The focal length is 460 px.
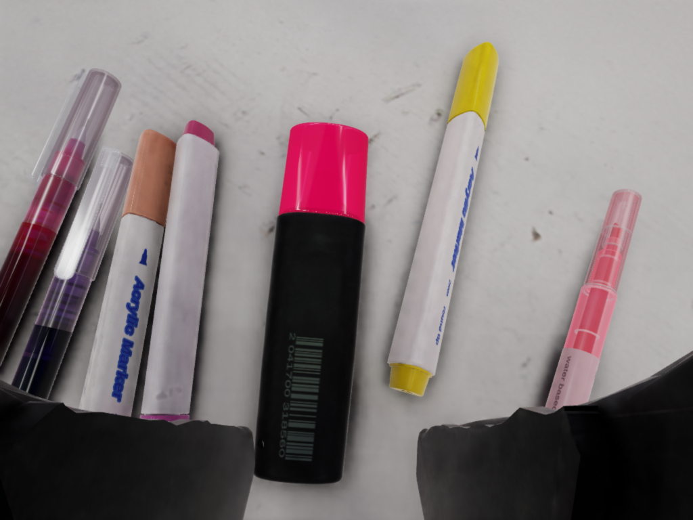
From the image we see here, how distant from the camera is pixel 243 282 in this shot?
0.488ft

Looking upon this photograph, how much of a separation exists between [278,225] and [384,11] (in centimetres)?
10.5

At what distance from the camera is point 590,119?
0.168 meters

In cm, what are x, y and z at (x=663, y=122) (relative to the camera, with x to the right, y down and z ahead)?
(11.5, -5.0, 16.8)

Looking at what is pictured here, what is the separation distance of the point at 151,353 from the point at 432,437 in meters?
0.086

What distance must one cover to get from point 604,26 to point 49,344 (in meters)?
0.225

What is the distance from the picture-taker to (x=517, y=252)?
152 mm

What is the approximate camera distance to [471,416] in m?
0.136

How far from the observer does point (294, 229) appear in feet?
0.445

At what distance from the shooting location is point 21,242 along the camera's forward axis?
0.462ft

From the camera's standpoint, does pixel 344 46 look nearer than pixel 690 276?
No

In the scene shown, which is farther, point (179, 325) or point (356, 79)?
point (356, 79)

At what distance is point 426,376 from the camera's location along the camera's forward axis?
0.433ft

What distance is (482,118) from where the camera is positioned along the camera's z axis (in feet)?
0.513

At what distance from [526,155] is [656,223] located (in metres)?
0.048

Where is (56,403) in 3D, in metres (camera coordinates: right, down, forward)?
(-0.020, 0.010, 0.032)
